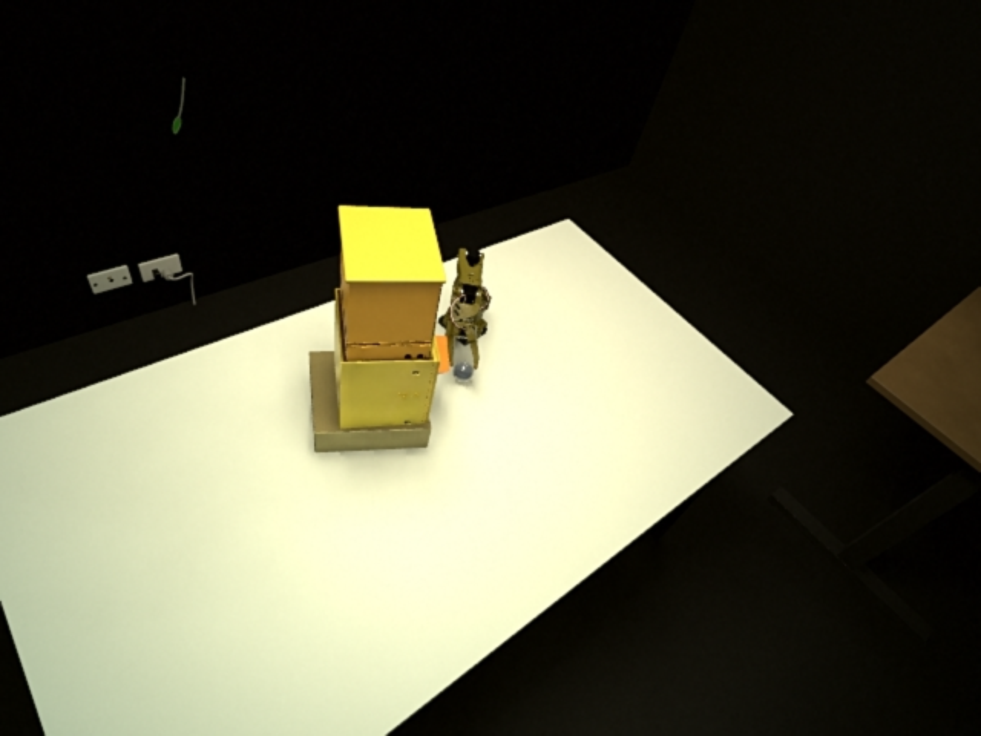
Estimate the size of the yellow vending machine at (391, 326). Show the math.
Physical size: about 43.1 cm
Edges: (391, 207), (391, 424)
Size in pixels = 424 - 207 = 217 px
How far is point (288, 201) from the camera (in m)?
2.425
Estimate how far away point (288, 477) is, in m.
1.239
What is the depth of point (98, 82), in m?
1.739
